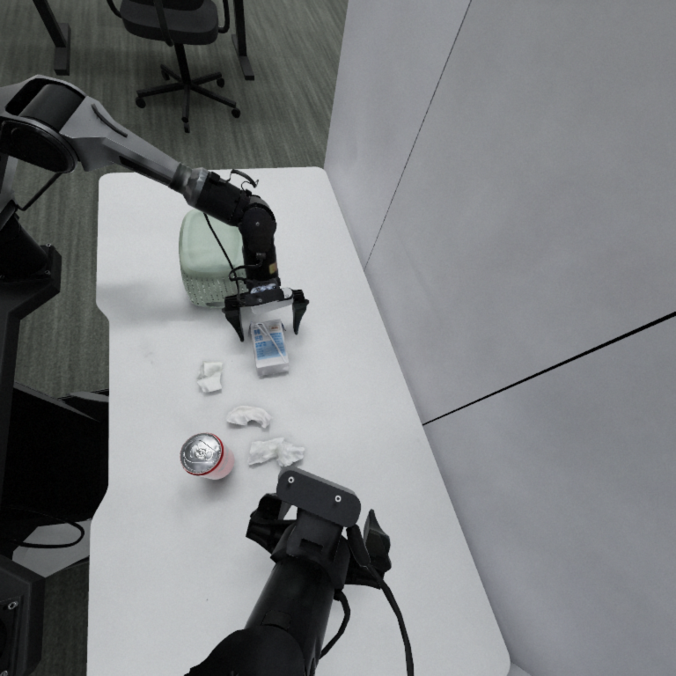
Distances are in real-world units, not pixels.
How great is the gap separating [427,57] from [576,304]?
409mm

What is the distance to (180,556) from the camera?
0.493 m

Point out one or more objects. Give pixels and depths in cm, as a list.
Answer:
- crumpled white tissue (212,371): 62.5 cm
- red soda can (210,458): 43.2 cm

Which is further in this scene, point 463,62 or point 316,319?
point 316,319

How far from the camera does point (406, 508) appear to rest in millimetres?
579

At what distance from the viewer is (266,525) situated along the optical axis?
0.320 metres

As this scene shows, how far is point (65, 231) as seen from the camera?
5.116ft

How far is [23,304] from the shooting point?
606mm

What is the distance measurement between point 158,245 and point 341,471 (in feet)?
2.126

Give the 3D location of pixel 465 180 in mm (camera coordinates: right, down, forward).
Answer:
(171, -211, 423)

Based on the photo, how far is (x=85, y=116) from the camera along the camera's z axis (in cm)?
37.9

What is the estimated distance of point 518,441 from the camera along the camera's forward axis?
0.415 metres

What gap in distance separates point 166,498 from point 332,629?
333 mm

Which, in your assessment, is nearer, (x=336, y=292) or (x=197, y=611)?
(x=197, y=611)

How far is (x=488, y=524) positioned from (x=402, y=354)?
33.6cm

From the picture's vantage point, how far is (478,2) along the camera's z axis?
0.356 meters

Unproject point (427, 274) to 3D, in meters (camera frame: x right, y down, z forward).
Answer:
(0.155, -0.111, 0.546)

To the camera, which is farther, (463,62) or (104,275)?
(104,275)
